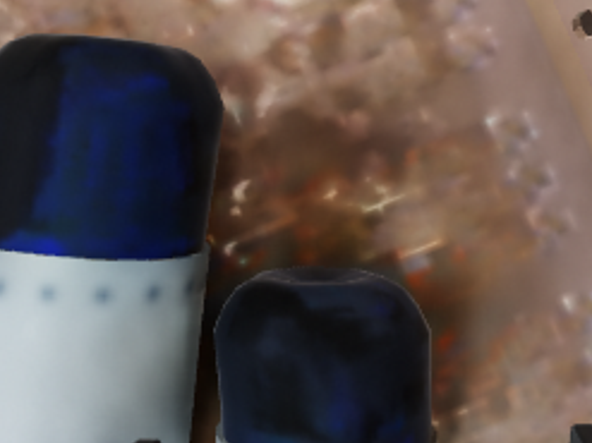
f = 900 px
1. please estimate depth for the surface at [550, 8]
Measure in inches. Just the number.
5.8
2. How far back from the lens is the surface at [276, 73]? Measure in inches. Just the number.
6.5
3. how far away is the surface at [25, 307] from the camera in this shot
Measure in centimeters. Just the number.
13.2
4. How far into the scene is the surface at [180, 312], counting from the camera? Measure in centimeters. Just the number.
14.2
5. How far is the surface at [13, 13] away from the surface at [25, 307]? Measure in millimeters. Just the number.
67
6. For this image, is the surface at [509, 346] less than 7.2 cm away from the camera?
no
